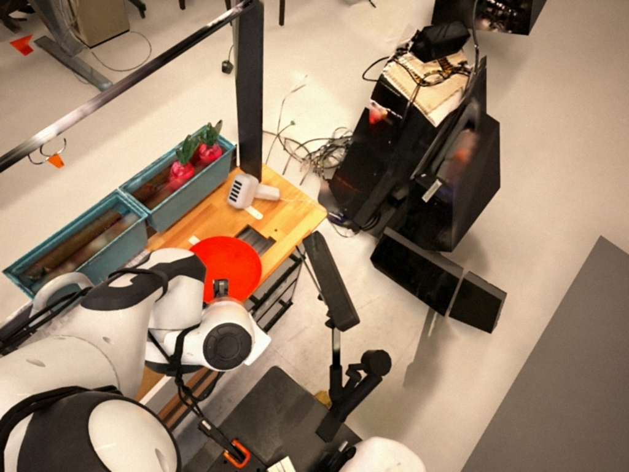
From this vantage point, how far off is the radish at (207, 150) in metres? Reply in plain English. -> Somewhere near 1.03 metres.
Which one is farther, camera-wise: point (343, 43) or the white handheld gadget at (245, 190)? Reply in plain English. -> Point (343, 43) is farther.
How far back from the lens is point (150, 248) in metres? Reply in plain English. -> It's 1.07 metres away.
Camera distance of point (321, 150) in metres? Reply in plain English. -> 2.06 metres or so.
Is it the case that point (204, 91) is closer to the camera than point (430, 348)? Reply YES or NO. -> NO
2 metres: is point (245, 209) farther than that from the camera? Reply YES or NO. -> NO
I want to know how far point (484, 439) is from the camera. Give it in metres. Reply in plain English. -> The depth is 1.51 metres.
